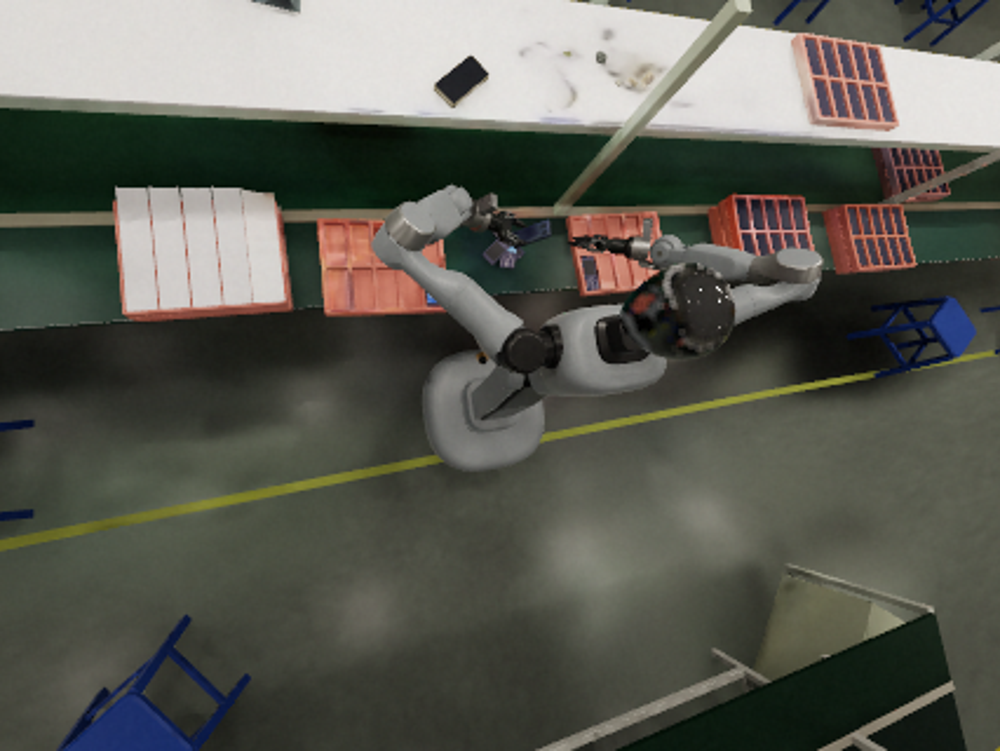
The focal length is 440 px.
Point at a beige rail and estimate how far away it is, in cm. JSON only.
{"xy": [43, 221], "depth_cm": 122.6}
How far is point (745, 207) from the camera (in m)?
1.806
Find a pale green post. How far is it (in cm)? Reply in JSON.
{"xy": [602, 160], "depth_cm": 136.7}
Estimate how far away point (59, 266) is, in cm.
122.8
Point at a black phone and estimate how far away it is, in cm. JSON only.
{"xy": [456, 88], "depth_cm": 109.8}
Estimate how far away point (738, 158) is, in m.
2.021
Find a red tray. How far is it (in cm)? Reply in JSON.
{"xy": [179, 233], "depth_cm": 120.4}
